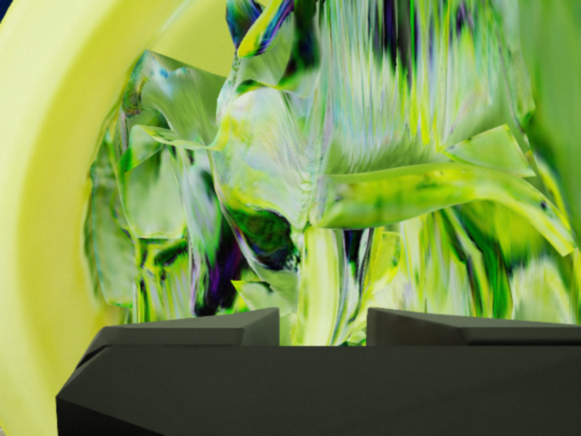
closer one? the green stalk at (322,279) / pixel (60,371)
Tell me briefly.
Answer:
Should be the green stalk at (322,279).
So which is further, the green leaf at (254,296) or pixel (82,351)? Tell me briefly.
Answer:
It's pixel (82,351).
Figure out whether pixel (135,389) or pixel (429,50) is nearer the camera. Tell me briefly.
Answer:
Pixel (135,389) sits closer.
What's the distance from my viewpoint to pixel (399,139)? Tell me briefly.
Answer:
That's 17.6 centimeters.
Any idea how far the green stalk at (322,279) is from the green leaf at (254,296)? Tell me briefly.
Answer:
That's roughly 2.2 centimeters.
Work out how far pixel (167,170) is from the camera's viewpoint. Tell me briefly.
Answer:
About 24.8 centimeters from the camera.
How far is pixel (546,222) away from pixel (135,389)? Tell me briefly.
Answer:
Around 13.4 centimeters, point to point.
